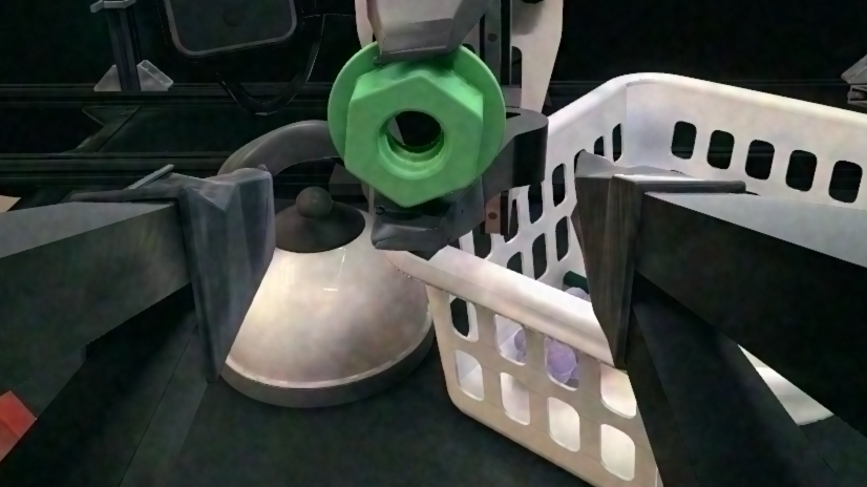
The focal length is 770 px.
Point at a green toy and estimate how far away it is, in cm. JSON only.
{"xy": [465, 157], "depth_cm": 14.0}
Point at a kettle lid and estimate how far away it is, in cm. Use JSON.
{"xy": [320, 216], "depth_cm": 40.8}
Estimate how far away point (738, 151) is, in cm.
49.0
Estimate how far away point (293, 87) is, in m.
0.292
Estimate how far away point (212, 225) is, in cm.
8.7
